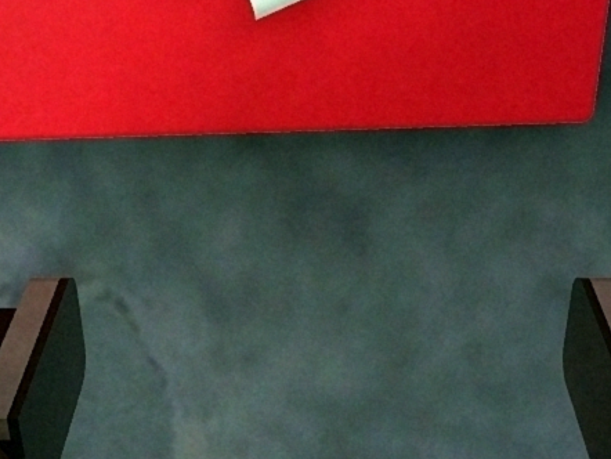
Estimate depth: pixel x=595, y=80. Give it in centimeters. ~20.9 centimeters
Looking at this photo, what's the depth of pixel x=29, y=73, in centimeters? ~19.4 centimeters
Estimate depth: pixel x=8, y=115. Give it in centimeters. ~19.7 centimeters
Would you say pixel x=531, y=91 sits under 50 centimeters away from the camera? yes
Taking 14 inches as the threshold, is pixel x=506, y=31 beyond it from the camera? no
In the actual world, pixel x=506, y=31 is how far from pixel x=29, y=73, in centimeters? ~9.3 centimeters
